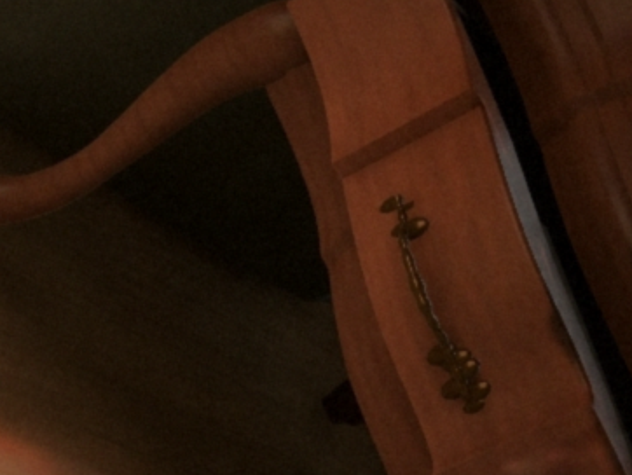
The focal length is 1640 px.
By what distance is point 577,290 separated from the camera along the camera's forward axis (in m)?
1.244

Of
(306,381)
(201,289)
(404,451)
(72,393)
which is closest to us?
(404,451)

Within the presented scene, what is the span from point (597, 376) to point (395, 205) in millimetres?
138

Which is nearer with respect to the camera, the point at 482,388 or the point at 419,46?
the point at 482,388

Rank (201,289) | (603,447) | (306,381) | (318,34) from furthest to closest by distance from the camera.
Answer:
1. (306,381)
2. (201,289)
3. (318,34)
4. (603,447)

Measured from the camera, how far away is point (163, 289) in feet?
4.647

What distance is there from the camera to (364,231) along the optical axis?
87.9 cm

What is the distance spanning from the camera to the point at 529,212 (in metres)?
0.861

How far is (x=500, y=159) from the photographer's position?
2.812ft

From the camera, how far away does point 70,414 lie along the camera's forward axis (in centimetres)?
118.6

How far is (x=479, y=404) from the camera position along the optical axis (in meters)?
0.827

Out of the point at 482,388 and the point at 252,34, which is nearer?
the point at 482,388

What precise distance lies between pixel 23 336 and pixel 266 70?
307mm

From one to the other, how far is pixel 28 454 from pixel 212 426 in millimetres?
286

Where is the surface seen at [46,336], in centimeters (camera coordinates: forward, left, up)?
(120.6, 19.9, -7.3)

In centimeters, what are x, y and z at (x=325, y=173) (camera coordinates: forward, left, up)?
(98.3, -0.6, 3.8)

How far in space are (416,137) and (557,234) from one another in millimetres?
399

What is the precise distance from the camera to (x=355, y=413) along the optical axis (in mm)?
1566

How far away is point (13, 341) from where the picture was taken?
1.162 meters

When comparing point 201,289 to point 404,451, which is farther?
point 201,289

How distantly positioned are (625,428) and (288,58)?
0.396 meters

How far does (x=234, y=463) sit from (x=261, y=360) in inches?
6.50

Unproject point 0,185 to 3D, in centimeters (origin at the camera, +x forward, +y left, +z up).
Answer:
(108.2, 20.9, 3.4)
